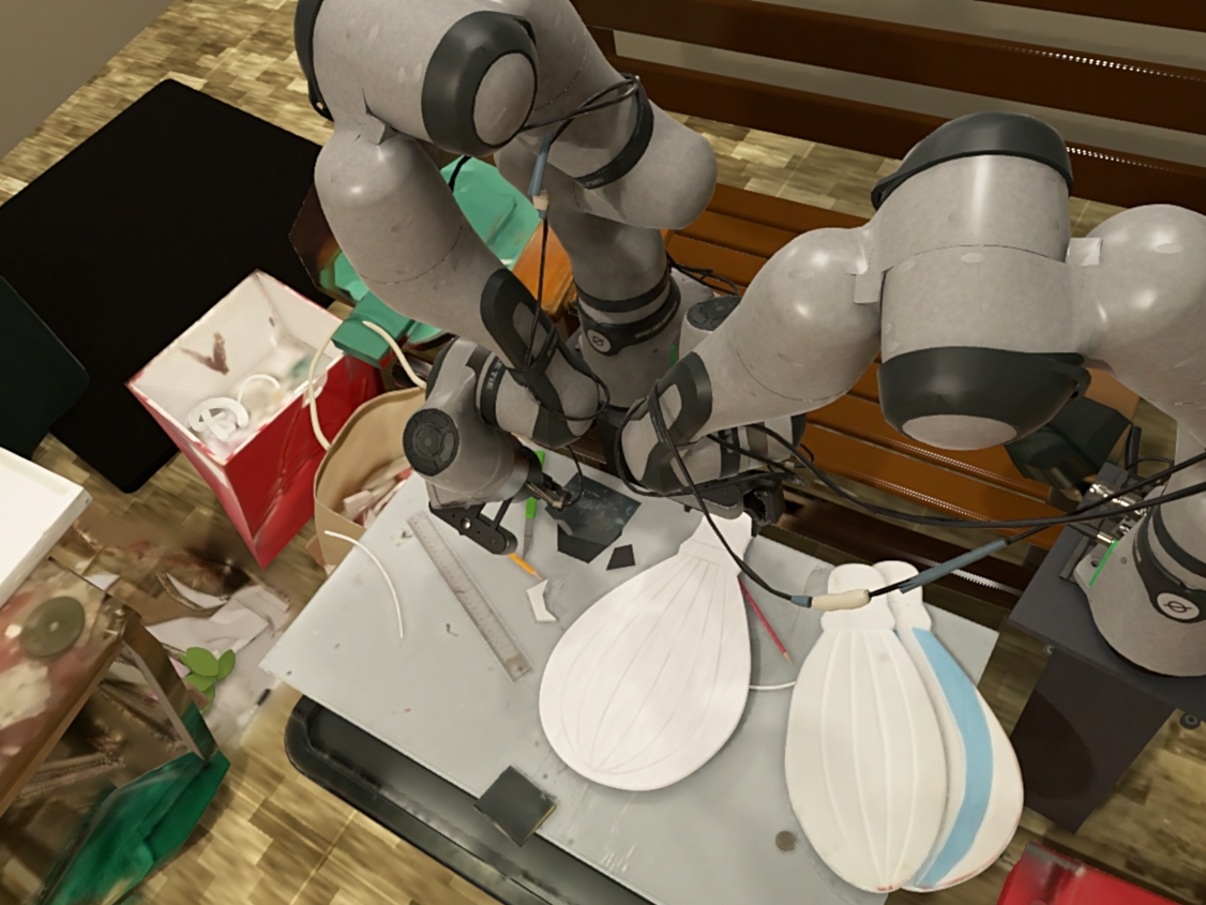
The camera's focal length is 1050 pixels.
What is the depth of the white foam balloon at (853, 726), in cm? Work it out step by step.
True size ≈ 31.5 cm
Endpoints: (820, 618), (902, 886)
Apparent size = √((902 - 820)² + (886 - 618)²) = 280 px
Distance = focal length × true size / apparent size = 1050 × 31.5 / 280 = 118.1 cm
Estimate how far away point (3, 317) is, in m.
2.23
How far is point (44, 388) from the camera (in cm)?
237.3
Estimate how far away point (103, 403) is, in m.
2.44
